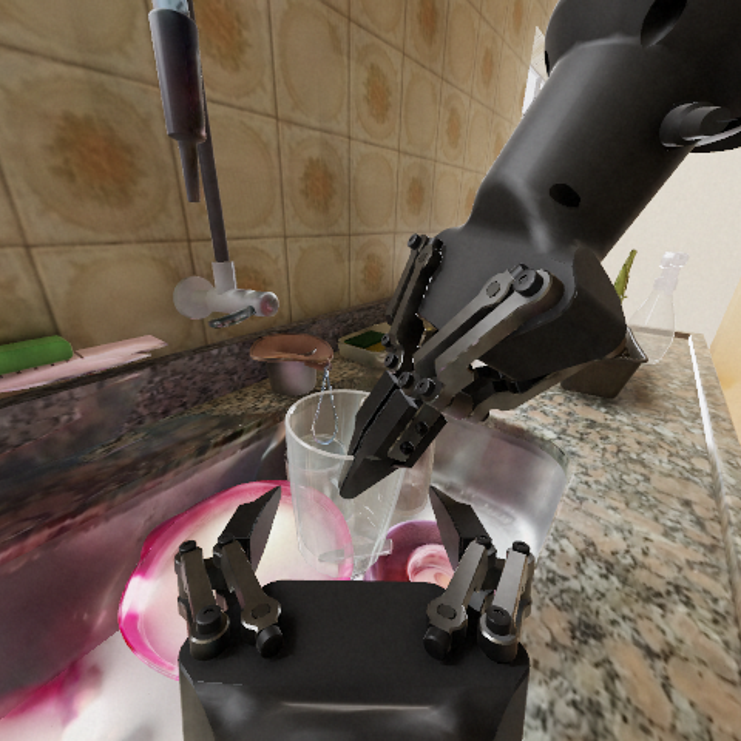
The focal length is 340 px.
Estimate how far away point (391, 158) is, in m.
0.670
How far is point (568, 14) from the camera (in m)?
0.099
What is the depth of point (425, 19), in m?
0.642
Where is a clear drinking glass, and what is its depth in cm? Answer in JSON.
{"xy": [315, 491], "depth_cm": 16.4}
